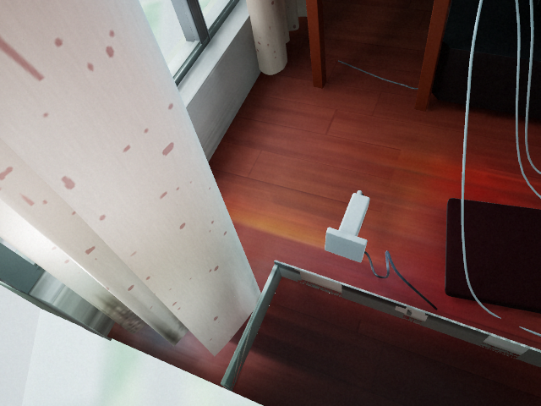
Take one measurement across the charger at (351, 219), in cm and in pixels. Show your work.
Actual size ~ 16.2 cm
Edge pixels: (341, 256), (360, 190)
Apparent size = sqrt((360 - 341)**2 + (256 - 190)**2) = 69 px
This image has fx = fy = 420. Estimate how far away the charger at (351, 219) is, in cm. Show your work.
Distance = focal length * actual size / apparent size = 420 * 16.2 / 69 = 98.6 cm
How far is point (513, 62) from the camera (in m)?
1.22
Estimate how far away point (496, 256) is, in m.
1.13
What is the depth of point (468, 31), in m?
1.29
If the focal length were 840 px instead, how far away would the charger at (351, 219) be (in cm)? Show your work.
Distance = focal length * actual size / apparent size = 840 * 16.2 / 69 = 197.2 cm
